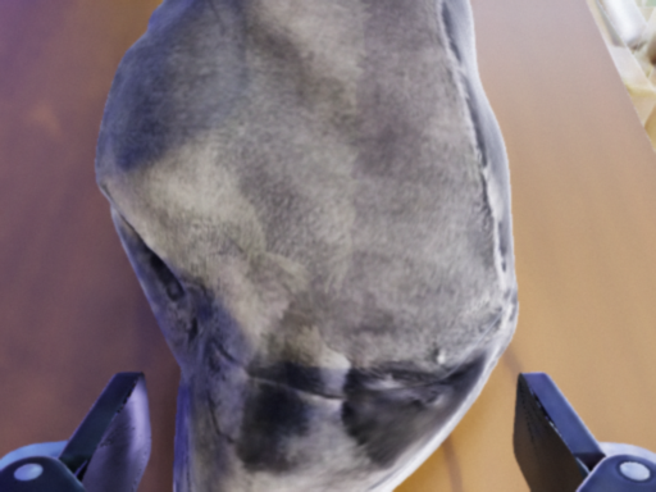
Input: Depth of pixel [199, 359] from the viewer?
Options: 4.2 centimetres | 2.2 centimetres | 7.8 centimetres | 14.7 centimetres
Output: 14.7 centimetres
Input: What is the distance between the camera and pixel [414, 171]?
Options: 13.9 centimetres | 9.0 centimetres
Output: 13.9 centimetres
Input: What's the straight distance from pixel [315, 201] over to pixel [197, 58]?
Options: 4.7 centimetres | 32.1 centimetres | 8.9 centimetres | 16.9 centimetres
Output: 4.7 centimetres
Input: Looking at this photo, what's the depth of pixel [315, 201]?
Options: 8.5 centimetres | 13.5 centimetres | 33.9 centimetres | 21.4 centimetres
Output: 13.5 centimetres
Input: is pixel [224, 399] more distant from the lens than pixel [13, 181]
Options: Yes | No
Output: No
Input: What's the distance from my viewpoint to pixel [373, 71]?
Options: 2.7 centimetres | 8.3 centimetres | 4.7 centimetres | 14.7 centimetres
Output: 14.7 centimetres
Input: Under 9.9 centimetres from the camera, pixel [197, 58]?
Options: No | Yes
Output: No
